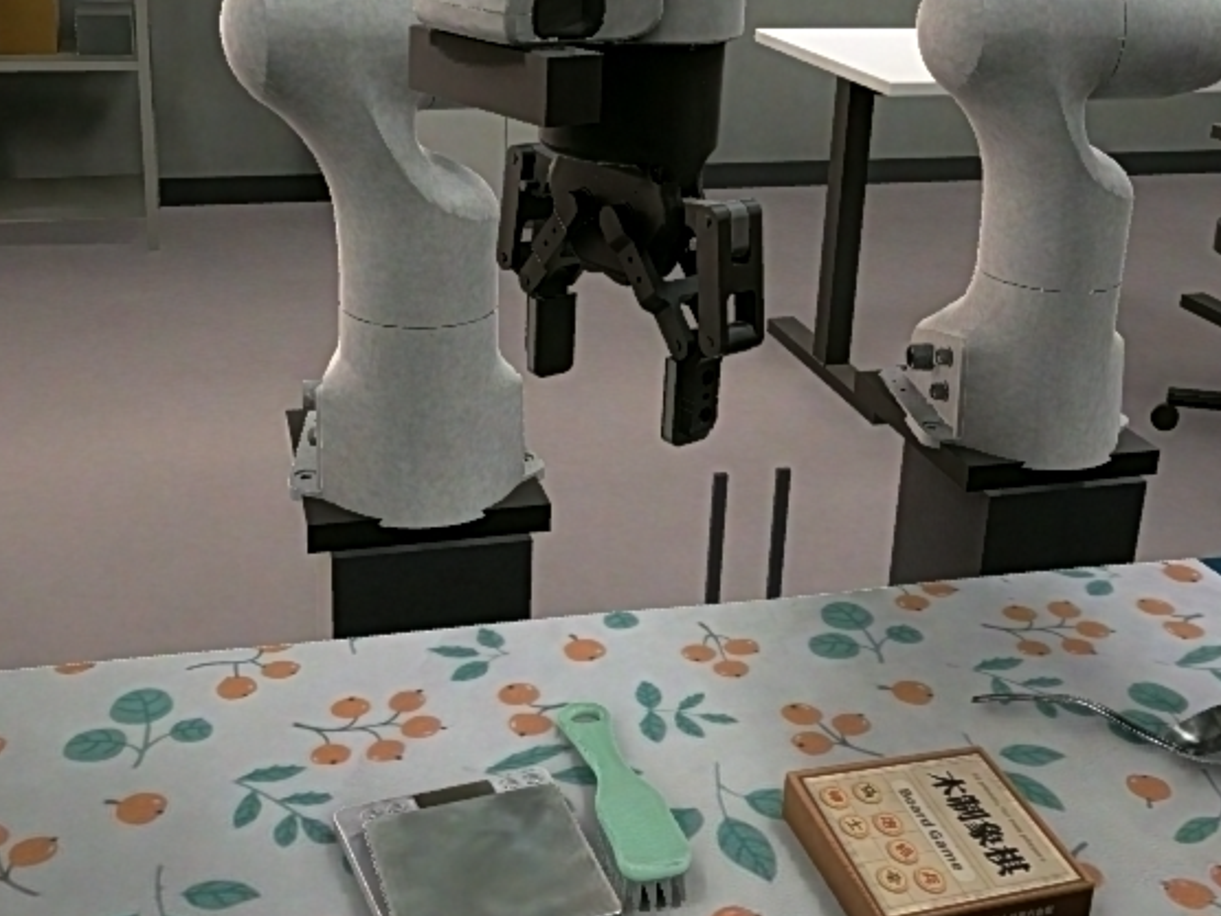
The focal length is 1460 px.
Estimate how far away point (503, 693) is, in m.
0.837
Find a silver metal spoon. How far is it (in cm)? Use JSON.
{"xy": [1211, 730], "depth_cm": 80.9}
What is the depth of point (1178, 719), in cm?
83.8
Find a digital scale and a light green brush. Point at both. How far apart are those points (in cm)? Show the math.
Digital scale: at (444, 884), depth ~ 66.1 cm
Light green brush: at (644, 831), depth ~ 69.3 cm
Offset across the image ~ 9.2 cm
Depth offset = 69.3 - 66.1 = 3.2 cm
Distance = sqrt(offset across the image**2 + depth offset**2) = sqrt(9.2**2 + 3.2**2) = 9.7 cm
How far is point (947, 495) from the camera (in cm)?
118.3
